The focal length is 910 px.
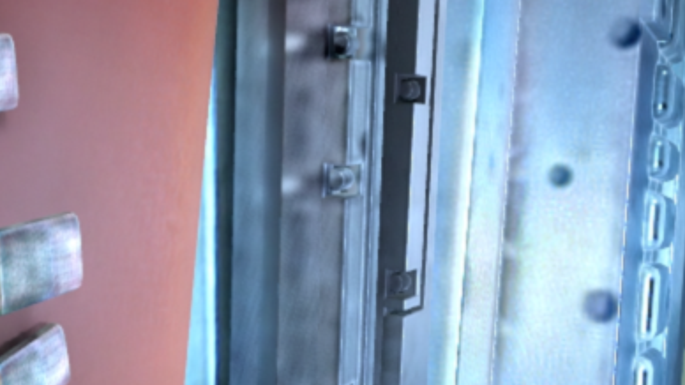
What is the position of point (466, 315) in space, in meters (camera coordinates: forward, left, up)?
(0.212, -0.029, -0.028)

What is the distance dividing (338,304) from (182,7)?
5.0 centimetres

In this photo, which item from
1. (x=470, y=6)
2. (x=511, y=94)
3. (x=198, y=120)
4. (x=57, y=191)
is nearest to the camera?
(x=57, y=191)

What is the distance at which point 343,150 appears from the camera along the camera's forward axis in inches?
5.36

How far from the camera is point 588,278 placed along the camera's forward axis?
0.222m

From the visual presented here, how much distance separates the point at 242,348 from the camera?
151 mm

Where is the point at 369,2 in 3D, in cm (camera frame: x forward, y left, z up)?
(13.8, -0.4, 2.9)

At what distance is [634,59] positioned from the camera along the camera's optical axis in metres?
0.219

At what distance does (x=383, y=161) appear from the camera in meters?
0.163

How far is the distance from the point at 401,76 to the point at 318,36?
0.101 feet

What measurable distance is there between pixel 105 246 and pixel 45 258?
0.029m

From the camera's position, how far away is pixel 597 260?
22.2cm

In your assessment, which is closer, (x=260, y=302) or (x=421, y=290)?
(x=260, y=302)

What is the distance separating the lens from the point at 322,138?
137 millimetres

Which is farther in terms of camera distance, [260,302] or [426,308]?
[426,308]

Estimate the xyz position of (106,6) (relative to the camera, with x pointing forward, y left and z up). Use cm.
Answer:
(11.6, 3.0, 2.4)

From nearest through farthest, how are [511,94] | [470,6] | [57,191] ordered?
1. [57,191]
2. [470,6]
3. [511,94]

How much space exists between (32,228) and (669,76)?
0.193m

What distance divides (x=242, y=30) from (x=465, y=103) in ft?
0.258

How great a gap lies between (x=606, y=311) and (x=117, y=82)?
144mm

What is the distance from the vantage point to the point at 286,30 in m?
0.138

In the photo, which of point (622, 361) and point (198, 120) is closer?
point (198, 120)

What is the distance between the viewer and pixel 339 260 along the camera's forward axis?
0.138 metres
